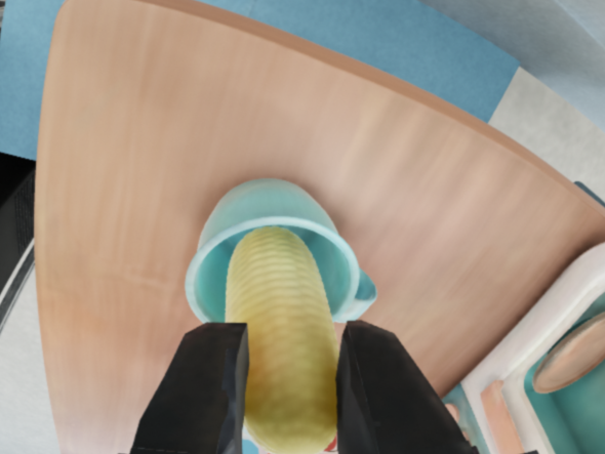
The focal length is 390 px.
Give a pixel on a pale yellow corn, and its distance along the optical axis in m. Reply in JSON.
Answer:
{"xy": [283, 283], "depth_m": 0.111}

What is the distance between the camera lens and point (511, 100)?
0.864 m

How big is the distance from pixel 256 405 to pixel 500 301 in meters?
0.195

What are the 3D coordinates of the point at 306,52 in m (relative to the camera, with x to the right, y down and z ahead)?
(0.002, -0.061, 0.129)

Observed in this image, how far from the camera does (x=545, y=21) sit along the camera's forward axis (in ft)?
0.747

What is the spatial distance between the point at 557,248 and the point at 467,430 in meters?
0.143

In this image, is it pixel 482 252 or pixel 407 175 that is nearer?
pixel 407 175

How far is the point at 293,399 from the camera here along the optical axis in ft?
0.276

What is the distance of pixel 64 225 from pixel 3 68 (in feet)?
0.791

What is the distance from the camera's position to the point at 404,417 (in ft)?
0.205

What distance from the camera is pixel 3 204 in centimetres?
45.7

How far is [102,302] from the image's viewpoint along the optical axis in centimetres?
17.9

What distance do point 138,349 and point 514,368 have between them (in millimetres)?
239

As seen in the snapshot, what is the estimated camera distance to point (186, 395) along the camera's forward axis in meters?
0.065

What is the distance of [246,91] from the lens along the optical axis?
0.133 m

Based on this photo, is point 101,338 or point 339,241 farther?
point 101,338

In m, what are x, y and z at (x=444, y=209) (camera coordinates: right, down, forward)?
(0.066, -0.008, 0.176)

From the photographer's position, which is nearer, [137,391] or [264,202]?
[264,202]
